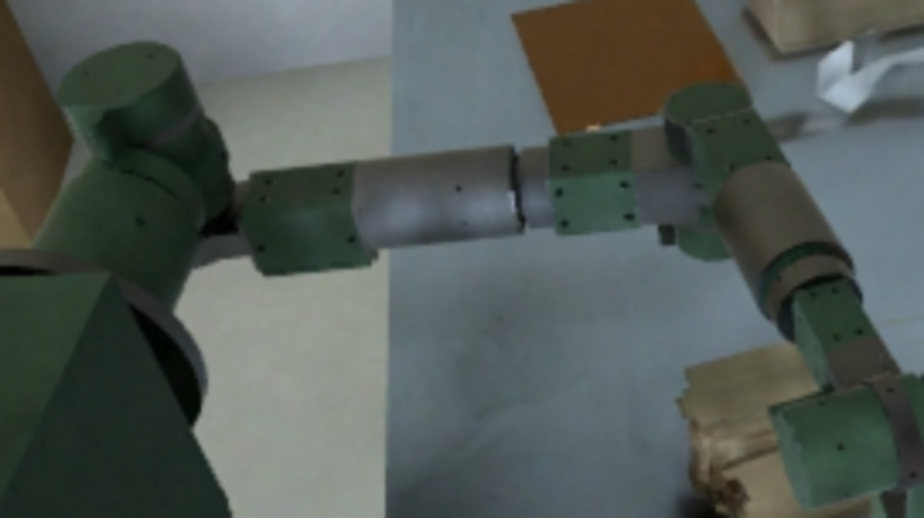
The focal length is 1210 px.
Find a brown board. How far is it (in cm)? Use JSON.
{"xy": [598, 63], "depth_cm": 153.4}
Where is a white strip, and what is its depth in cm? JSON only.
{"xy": [833, 73], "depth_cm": 145.1}
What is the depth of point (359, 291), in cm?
243.3
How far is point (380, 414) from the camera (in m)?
2.196
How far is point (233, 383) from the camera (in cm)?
228.6
